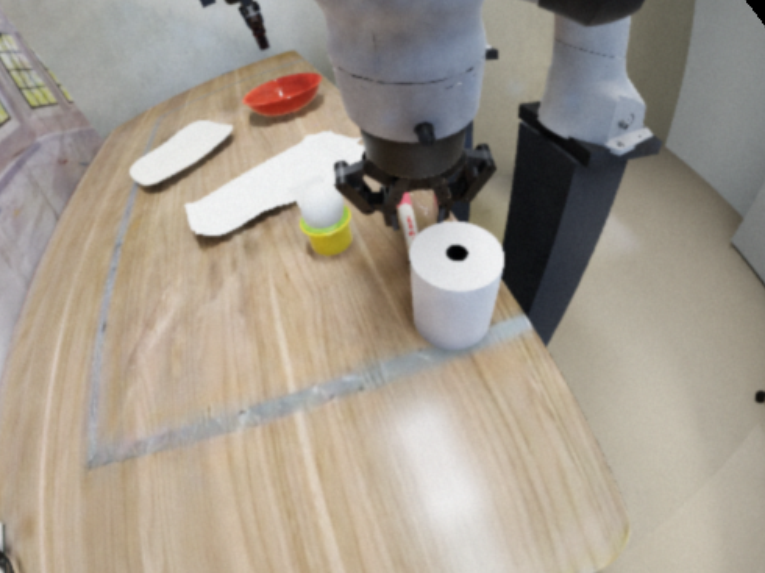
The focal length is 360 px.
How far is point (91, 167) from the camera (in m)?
0.819
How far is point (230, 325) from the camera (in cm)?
35.8
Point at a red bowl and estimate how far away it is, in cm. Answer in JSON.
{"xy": [297, 86], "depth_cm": 65.7}
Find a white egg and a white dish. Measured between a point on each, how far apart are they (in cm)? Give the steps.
White egg: pixel (320, 199), depth ≈ 32.6 cm
White dish: pixel (145, 170), depth ≈ 63.0 cm
Gap in the image plane ≈ 44.2 cm
Depth gap = 63.0 − 32.6 = 30.4 cm
Distance = √(gap in the image plane² + depth gap²) = √(44.2² + 30.4²) = 53.6 cm
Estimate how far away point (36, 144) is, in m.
0.587
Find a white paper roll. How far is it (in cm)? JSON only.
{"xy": [447, 311], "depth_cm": 24.9}
